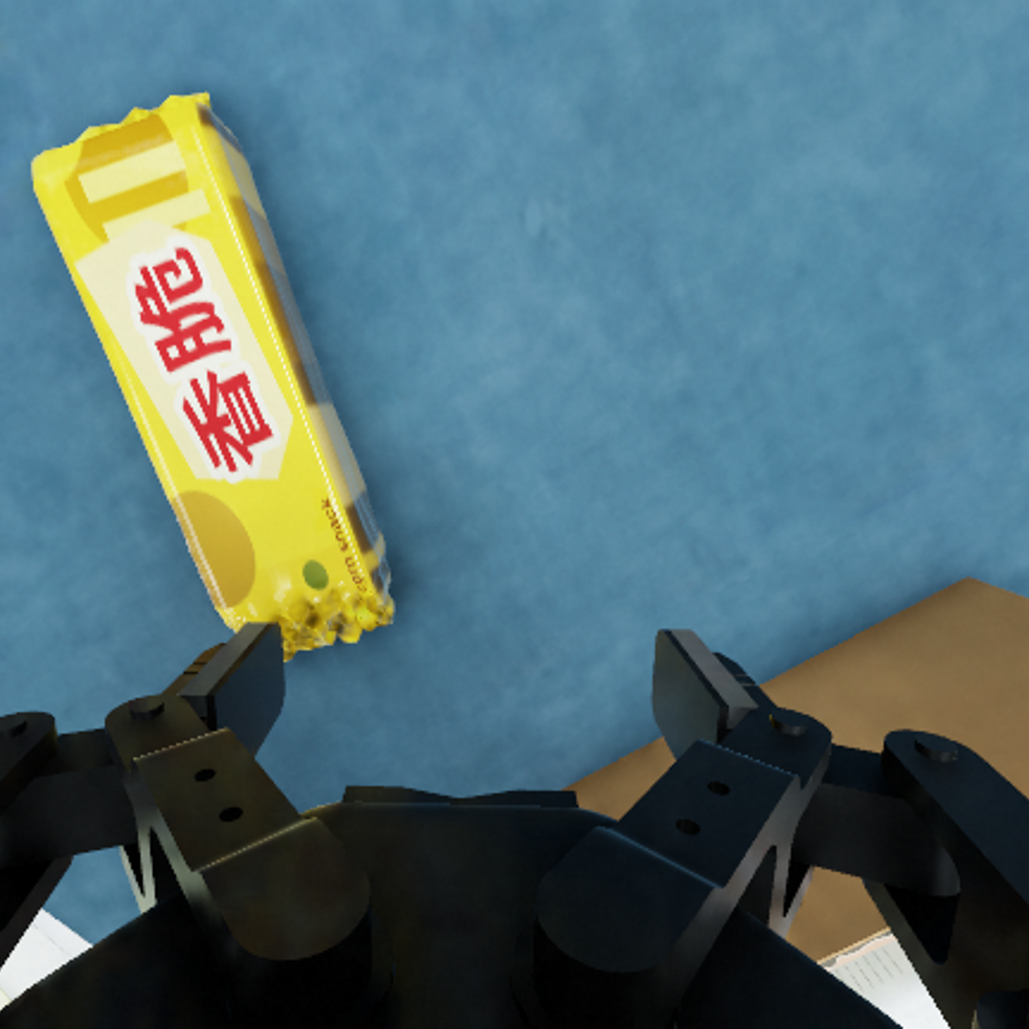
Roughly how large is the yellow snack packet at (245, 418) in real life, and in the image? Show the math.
True size ≈ 17.8 cm
Edges: (118, 124), (339, 635)
Apparent size = √((339 − 118)² + (635 − 124)²) = 557 px
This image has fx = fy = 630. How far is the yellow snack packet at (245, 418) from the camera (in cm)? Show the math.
Distance = focal length × true size / apparent size = 630 × 17.8 / 557 = 20.1 cm
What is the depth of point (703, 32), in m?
0.223
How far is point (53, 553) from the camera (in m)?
0.256
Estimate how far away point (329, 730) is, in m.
0.274
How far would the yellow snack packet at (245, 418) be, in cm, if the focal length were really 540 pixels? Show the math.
Distance = focal length × true size / apparent size = 540 × 17.8 / 557 = 17.3 cm
